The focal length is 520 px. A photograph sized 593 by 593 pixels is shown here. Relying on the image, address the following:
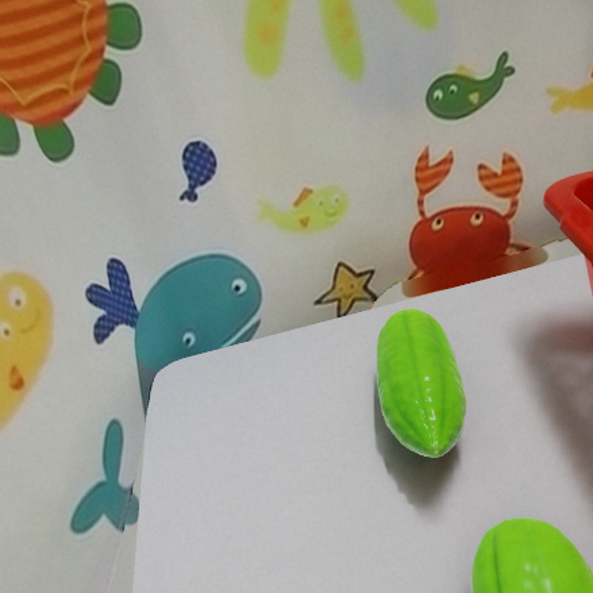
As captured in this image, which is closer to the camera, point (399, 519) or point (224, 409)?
point (399, 519)

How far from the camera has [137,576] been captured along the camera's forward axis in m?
0.27

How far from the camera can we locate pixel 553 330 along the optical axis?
0.39 meters

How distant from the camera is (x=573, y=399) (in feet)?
1.07

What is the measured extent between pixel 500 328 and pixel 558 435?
0.11 meters

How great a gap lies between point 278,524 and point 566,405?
187 millimetres

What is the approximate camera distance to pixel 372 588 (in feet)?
0.81

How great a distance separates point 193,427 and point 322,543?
5.35 inches

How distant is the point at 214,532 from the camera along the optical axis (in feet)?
0.95

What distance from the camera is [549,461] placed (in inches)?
11.42

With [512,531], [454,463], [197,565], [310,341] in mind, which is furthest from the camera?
[310,341]

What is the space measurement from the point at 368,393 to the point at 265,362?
0.09 meters

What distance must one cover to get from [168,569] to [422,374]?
17.5cm

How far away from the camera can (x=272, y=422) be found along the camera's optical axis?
358 mm

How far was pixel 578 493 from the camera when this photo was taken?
10.62 inches

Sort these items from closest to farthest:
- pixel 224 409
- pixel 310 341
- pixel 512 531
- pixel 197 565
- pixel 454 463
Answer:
pixel 512 531 < pixel 197 565 < pixel 454 463 < pixel 224 409 < pixel 310 341

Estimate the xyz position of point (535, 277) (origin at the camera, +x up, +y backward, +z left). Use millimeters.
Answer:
(15, -452, -201)

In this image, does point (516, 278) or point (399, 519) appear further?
point (516, 278)

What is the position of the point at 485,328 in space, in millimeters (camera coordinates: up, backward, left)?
(-26, -404, -143)

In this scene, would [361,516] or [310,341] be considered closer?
[361,516]

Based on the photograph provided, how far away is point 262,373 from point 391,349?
0.397 feet

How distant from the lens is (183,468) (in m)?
0.34

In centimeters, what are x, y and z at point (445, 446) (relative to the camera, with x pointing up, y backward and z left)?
(-7.5, -26.0, -7.3)
